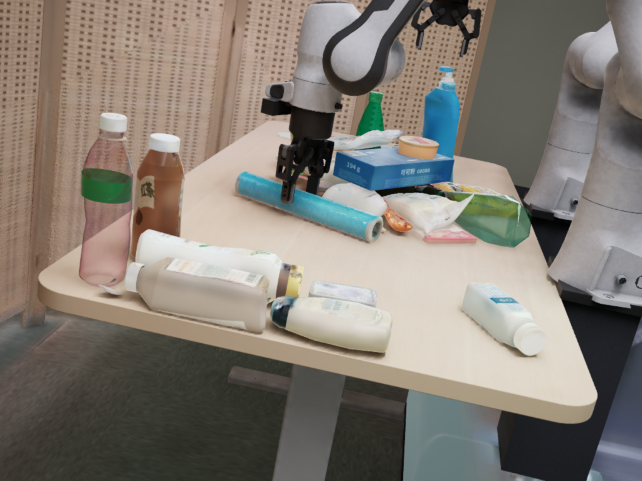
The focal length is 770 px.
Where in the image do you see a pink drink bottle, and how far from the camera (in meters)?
[111, 191], 0.894 meters

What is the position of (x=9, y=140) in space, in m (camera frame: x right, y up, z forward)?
(-0.849, 0.272, 2.084)

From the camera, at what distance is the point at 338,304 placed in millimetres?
911

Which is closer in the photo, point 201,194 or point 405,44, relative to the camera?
point 201,194

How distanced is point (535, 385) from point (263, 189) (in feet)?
2.140

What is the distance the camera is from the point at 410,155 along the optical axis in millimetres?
1480

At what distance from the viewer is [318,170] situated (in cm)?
136.8

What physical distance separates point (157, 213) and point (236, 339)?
217 mm

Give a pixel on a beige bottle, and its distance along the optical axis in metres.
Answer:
[168,276], 0.894 metres

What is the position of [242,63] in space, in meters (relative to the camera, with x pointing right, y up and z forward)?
(-0.232, 0.526, 2.273)

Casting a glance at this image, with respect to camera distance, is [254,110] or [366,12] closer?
[366,12]

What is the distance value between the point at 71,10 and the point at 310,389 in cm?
144.9

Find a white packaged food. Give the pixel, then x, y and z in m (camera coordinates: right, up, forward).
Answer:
[430,208], at (0.200, 0.059, 1.400)

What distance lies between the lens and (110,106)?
2.211 metres

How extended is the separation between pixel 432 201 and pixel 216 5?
109.7cm

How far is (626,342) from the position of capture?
3.980 ft

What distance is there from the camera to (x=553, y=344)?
1.018 meters

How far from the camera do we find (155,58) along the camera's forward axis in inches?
86.48

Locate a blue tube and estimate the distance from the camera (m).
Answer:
[321,213], 1.318 m

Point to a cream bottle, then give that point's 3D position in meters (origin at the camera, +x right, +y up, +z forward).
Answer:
(342, 332), at (0.024, -0.105, 0.877)

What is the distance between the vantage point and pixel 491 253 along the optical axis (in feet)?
4.441

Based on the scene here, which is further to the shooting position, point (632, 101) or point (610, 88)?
point (610, 88)
